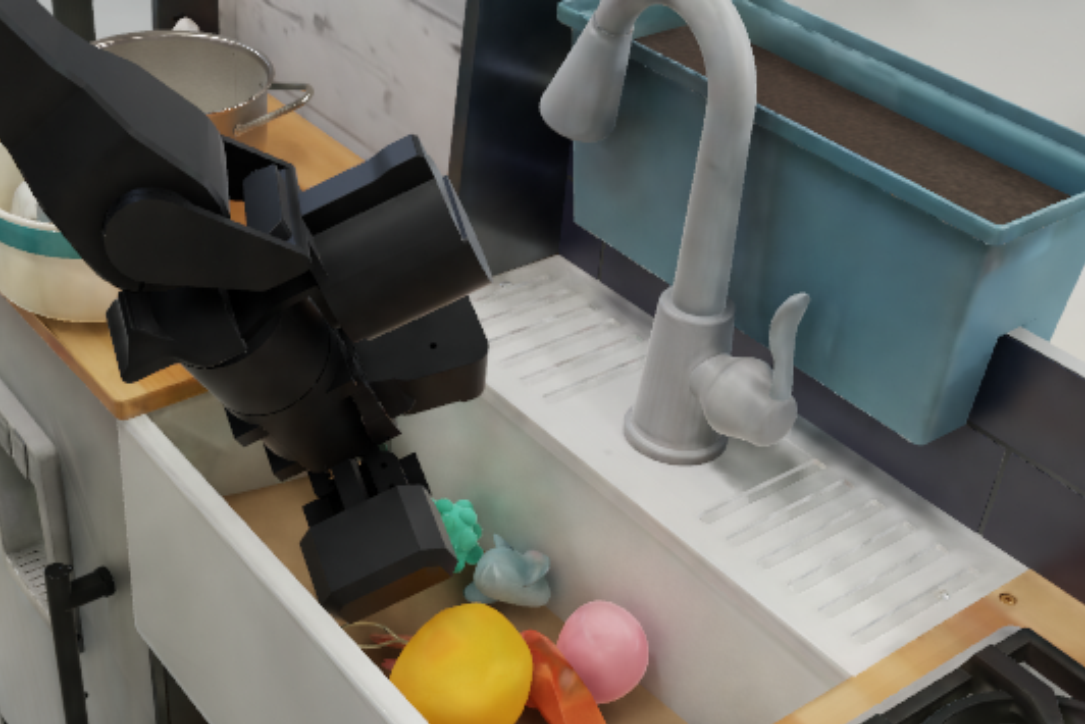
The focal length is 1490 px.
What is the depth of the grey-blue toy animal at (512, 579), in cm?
75.4
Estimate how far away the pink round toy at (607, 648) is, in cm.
69.0
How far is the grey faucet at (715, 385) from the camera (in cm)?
69.8
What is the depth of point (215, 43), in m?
0.926
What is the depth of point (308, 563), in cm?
66.0
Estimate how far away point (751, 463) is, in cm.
70.2
